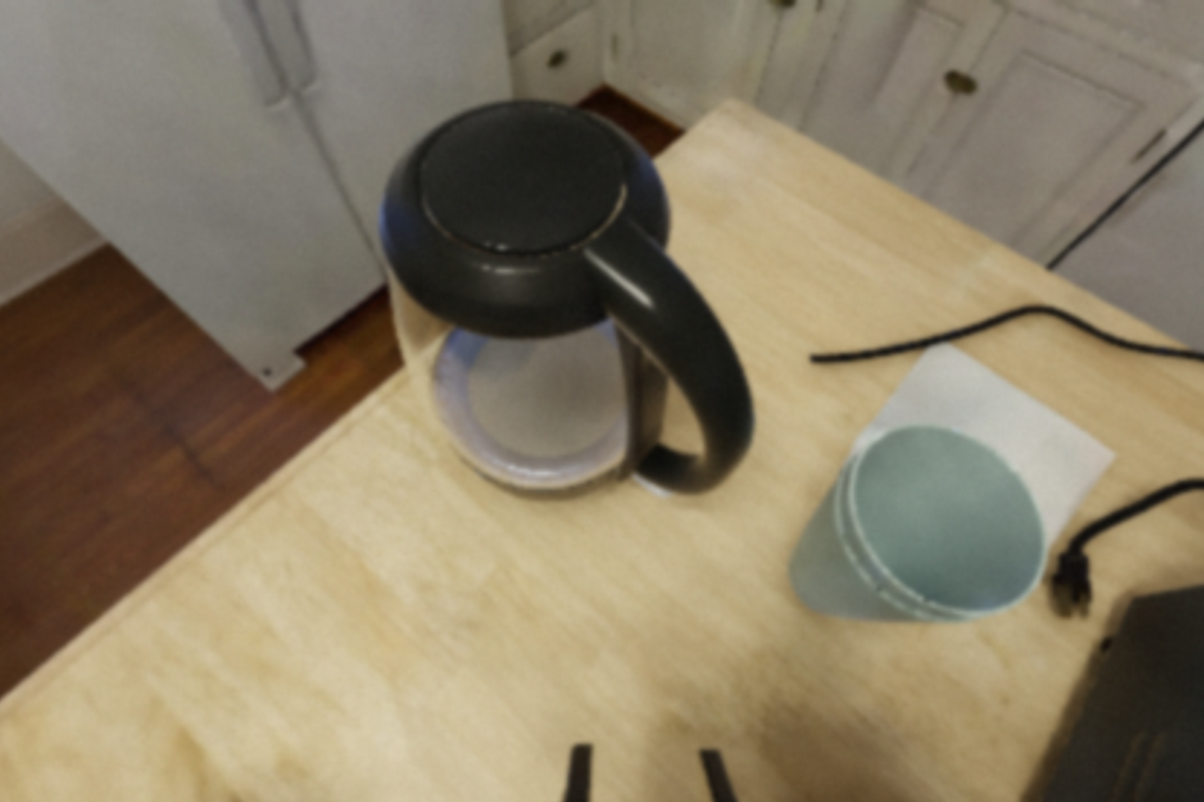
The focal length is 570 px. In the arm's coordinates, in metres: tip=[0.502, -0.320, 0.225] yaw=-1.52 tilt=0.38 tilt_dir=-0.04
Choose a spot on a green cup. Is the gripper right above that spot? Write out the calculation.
Green cup: pixel (947, 487)
Going straight down, the gripper lands at: (616, 738)
Gap right in the picture ≈ 0.170 m
Gap up in the picture ≈ 0.122 m
Picture right, in the arm's axes = (cos(yaw), sin(yaw)) = (cos(-1.52), sin(-1.52)) = (0.051, -0.999)
Picture up, in the arm's axes = (-sin(yaw), cos(yaw)) = (0.999, 0.051)
Move = gap right × picture right + gap up × picture up = 0.170 × (0.051, -0.999) + 0.122 × (0.999, 0.051) = (0.131, -0.164) m
Target = tip + move = (0.502, -0.320) + (0.131, -0.164) = (0.633, -0.484) m
Distance to move = √(0.131² + (-0.164)²) = 0.210 m
Lined up (within 0.02 m)? 0.210 ≥ 0.02, so no
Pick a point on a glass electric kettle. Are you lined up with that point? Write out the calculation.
Glass electric kettle: pixel (548, 345)
Going straight down, the gripper lands at: (616, 738)
Gap right in the picture ≈ -0.037 m
Gap up in the picture ≈ 0.151 m
Picture right, in the arm's axes = (cos(yaw), sin(yaw)) = (cos(-1.52), sin(-1.52)) = (0.051, -0.999)
Picture up, in the arm's axes = (-sin(yaw), cos(yaw)) = (0.999, 0.051)
Move = gap right × picture right + gap up × picture up = -0.037 × (0.051, -0.999) + 0.151 × (0.999, 0.051) = (0.149, 0.045) m
Target = tip + move = (0.502, -0.320) + (0.149, 0.045) = (0.651, -0.275) m
Distance to move = √(0.149² + 0.045²) = 0.156 m
Lined up (within 0.02 m)? 0.156 ≥ 0.02, so no
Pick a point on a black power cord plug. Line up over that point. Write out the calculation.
Black power cord plug: pixel (1078, 563)
Going straight down, the gripper lands at: (616, 738)
Gap right in the picture ≈ 0.302 m
Gap up in the picture ≈ 0.102 m
Picture right, in the arm's axes = (cos(yaw), sin(yaw)) = (cos(-1.52), sin(-1.52)) = (0.051, -0.999)
Picture up, in the arm's axes = (-sin(yaw), cos(yaw)) = (0.999, 0.051)
Move = gap right × picture right + gap up × picture up = 0.302 × (0.051, -0.999) + 0.102 × (0.999, 0.051) = (0.117, -0.296) m
Target = tip + move = (0.502, -0.320) + (0.117, -0.296) = (0.619, -0.616) m
Distance to move = √(0.117² + (-0.296)²) = 0.318 m
Already lined up (within 0.02 m)? 0.318 ≥ 0.02, so no
